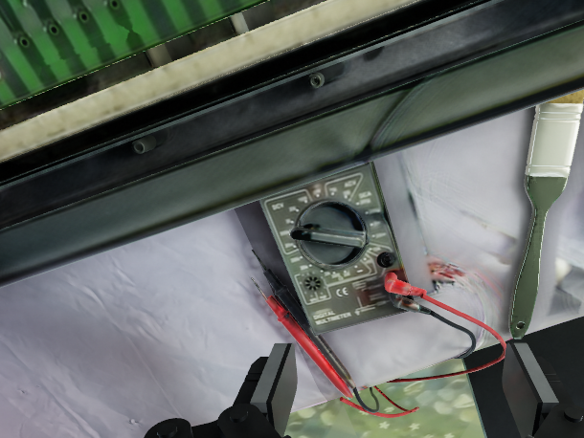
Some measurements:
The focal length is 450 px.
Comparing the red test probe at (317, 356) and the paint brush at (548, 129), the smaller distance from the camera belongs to the paint brush.
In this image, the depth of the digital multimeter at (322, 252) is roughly 25.1 centimetres.
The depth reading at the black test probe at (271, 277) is 27.4 centimetres.
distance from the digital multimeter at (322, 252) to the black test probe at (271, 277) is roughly 4.1 centimetres
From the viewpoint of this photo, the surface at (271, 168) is 21.2 centimetres away.
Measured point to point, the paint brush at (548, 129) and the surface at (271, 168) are 14.2 centimetres apart.
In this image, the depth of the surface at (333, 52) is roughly 22.3 centimetres.
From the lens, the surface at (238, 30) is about 21.7 centimetres away.
